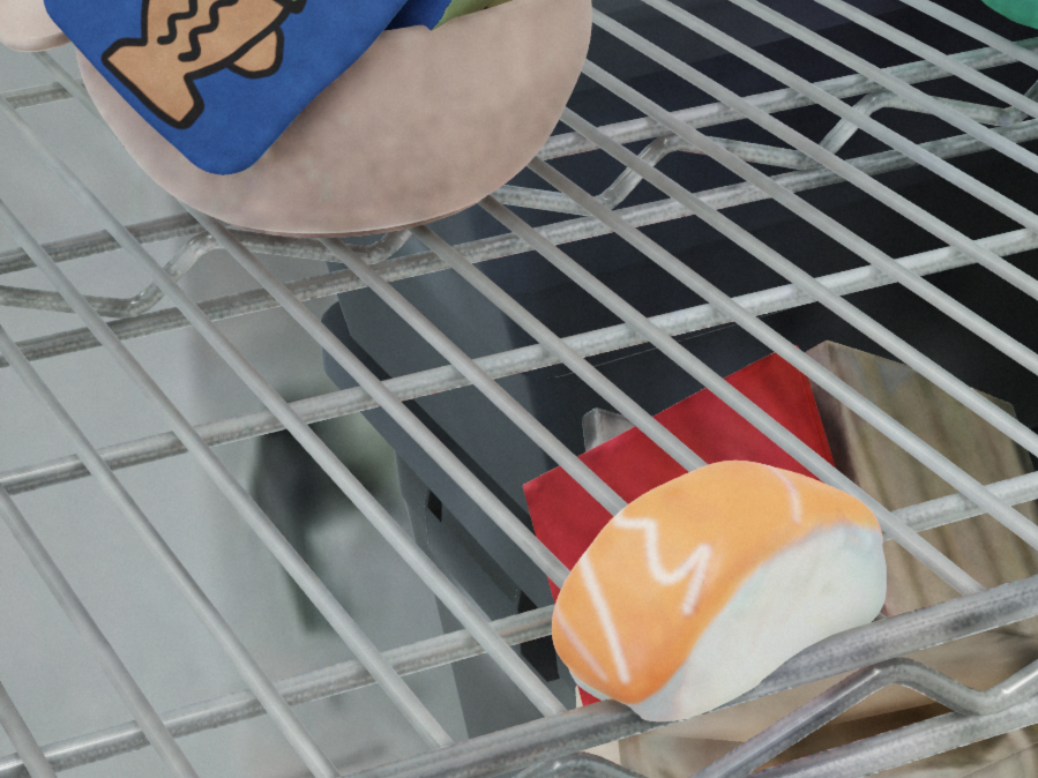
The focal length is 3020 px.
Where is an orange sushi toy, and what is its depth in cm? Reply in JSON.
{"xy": [708, 631], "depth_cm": 48.8}
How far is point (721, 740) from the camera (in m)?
1.00
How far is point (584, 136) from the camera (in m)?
0.75
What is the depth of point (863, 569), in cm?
51.1
